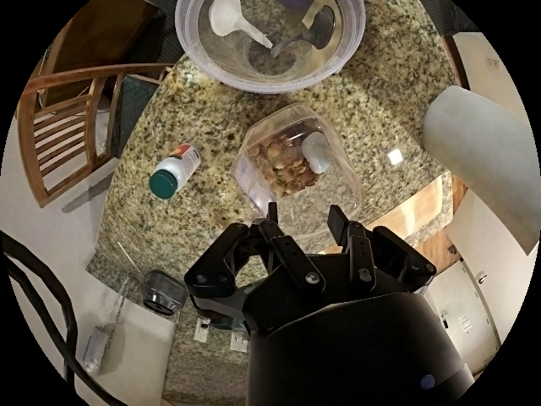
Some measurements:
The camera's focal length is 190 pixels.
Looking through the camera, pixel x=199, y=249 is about 18.0 in away.
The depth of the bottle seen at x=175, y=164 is 8.9 in.
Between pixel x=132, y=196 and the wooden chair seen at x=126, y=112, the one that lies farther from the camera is the wooden chair seen at x=126, y=112.
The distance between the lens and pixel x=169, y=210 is 14.8 in.
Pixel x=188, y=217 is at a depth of 15.3 in.
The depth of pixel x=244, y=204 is 14.3 in.
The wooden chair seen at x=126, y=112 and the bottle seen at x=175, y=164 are 23.7 in apart.
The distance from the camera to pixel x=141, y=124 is 10.2 in.
